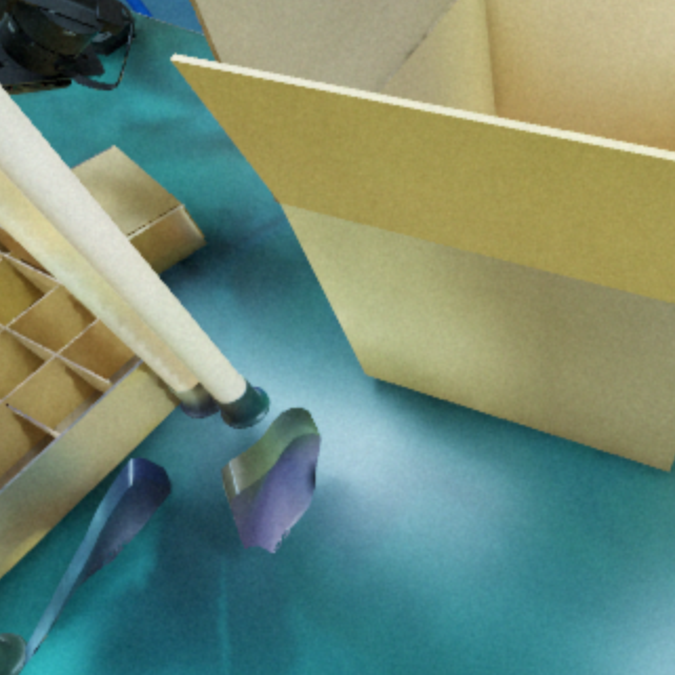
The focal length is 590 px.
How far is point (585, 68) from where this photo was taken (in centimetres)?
59.2

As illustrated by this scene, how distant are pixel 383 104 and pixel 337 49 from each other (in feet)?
0.62

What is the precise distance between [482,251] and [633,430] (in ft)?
0.65

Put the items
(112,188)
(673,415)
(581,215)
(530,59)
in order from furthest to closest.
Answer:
(112,188) > (530,59) > (673,415) > (581,215)

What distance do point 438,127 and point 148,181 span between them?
574mm

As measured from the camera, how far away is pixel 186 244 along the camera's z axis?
79.1cm

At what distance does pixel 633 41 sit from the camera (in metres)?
0.54

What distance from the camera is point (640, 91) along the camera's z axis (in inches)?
22.43

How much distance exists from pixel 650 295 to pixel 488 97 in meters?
0.43

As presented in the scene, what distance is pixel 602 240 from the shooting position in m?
0.30

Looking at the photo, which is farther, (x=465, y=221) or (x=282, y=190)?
(x=282, y=190)

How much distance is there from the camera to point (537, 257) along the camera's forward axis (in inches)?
13.53

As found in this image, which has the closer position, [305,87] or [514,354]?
[305,87]

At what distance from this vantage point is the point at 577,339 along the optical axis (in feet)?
1.25

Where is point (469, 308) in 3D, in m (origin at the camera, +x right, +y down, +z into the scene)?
(0.102, -0.023, 0.426)

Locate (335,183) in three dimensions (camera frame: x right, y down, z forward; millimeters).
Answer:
(9, -92, 394)

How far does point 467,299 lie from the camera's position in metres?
0.42
